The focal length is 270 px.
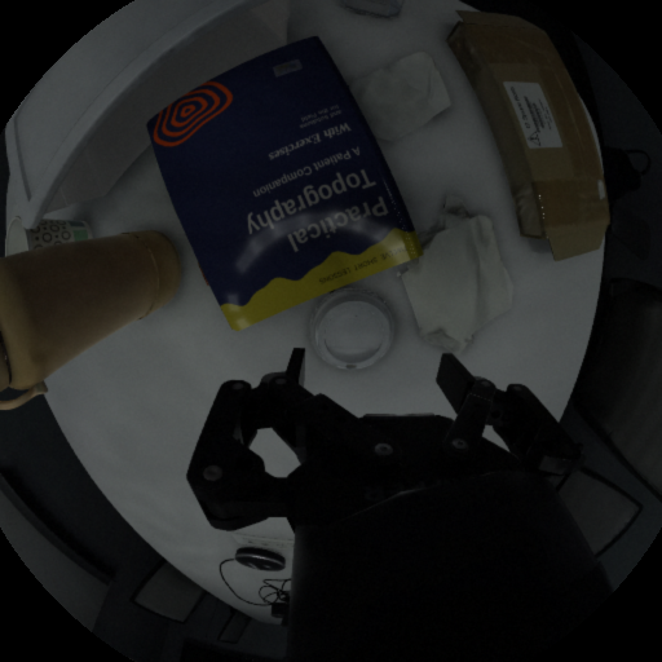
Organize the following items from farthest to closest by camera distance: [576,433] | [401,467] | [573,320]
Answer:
[576,433], [573,320], [401,467]

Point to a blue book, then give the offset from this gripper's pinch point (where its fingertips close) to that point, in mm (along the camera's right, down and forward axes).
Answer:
(278, 118), offset (-71, -194, -3)

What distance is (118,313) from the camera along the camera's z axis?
6.51 inches

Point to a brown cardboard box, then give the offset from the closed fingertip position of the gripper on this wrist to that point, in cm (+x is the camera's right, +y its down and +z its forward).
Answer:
(572,204), offset (22.6, -14.9, 0.1)

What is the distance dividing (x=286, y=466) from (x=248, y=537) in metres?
0.325

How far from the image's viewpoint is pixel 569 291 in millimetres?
262

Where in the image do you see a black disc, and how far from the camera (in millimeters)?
[261, 559], 472 millimeters

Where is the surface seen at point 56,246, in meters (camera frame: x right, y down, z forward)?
(-0.196, -0.060, 0.109)

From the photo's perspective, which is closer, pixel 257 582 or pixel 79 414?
pixel 79 414

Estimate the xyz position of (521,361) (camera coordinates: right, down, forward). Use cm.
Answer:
(26.4, 4.2, 30.0)

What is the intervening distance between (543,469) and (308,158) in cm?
24.6

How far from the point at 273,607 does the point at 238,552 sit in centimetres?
86.7

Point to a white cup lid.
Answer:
(338, 322)

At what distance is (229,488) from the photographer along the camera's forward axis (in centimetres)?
6.0

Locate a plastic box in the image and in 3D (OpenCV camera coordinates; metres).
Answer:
[228,52], at (-0.092, -0.249, 0.129)

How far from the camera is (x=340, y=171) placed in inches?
7.39

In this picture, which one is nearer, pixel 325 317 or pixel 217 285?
pixel 217 285

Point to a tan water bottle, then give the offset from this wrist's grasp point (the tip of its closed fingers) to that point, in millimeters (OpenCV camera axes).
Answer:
[35,296], offset (-194, -36, -91)

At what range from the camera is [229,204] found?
0.196m

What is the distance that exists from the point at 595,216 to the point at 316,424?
0.352 metres

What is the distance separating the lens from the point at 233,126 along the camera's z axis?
169mm

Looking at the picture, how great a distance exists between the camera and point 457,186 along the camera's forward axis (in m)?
0.226

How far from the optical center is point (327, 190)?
19.4cm
